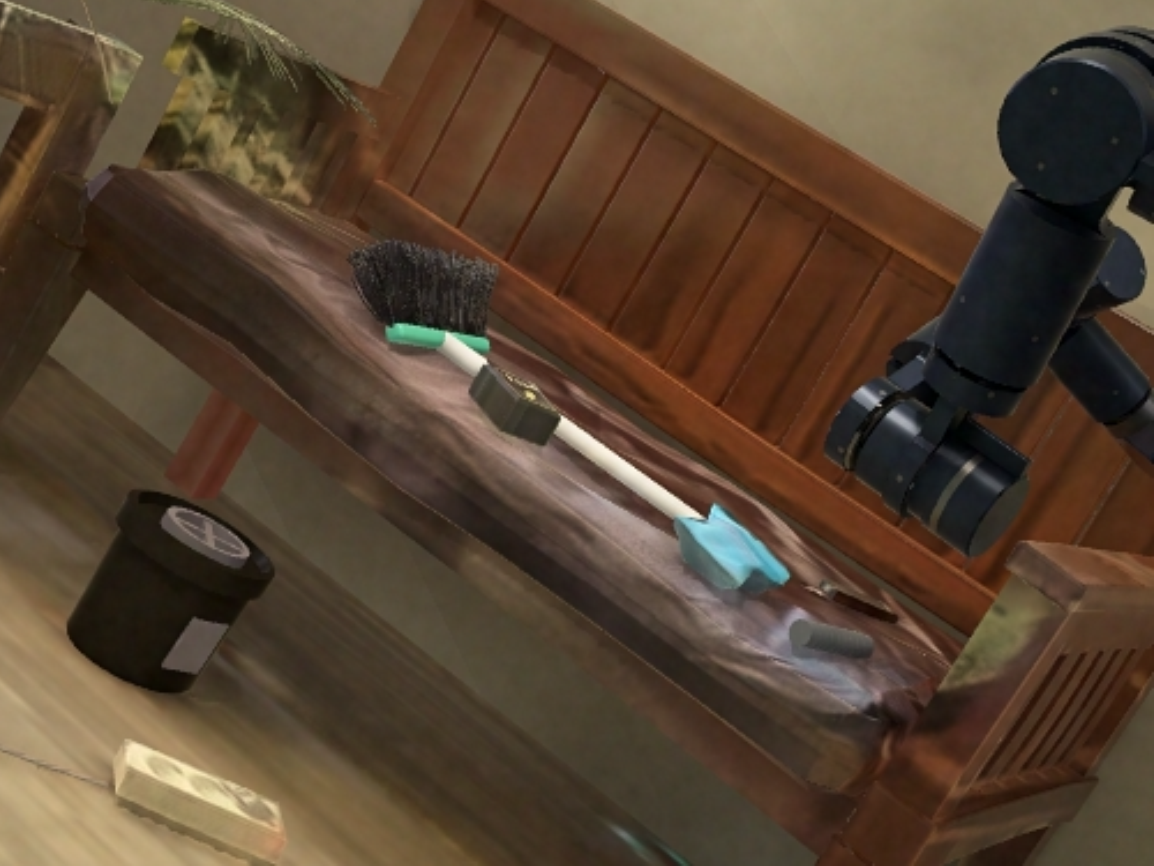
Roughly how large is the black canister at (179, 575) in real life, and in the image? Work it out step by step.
Physical span ≈ 20.2 cm
Opposite edges: (127, 681), (211, 513)
Apparent span = √((211 - 127)² + (681 - 513)²) = 188 px
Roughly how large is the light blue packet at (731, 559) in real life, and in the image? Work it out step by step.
Physical span ≈ 10.4 cm
Opposite edges: (689, 517), (762, 590)
Apparent span = √((762 - 689)² + (590 - 517)²) = 103 px
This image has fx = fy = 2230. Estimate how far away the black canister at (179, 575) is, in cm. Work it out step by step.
Depth = focal length · physical span / apparent span = 2230 · 20.2 / 188 = 239.6 cm
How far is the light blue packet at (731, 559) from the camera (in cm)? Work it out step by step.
Depth = focal length · physical span / apparent span = 2230 · 10.4 / 103 = 225.2 cm
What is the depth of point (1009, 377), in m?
1.576
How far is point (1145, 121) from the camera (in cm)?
137.9
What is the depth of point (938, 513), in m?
1.620
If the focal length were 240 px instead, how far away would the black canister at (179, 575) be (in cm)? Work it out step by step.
Depth = focal length · physical span / apparent span = 240 · 20.2 / 188 = 25.8 cm
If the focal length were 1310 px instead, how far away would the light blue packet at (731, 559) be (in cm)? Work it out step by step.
Depth = focal length · physical span / apparent span = 1310 · 10.4 / 103 = 132.3 cm
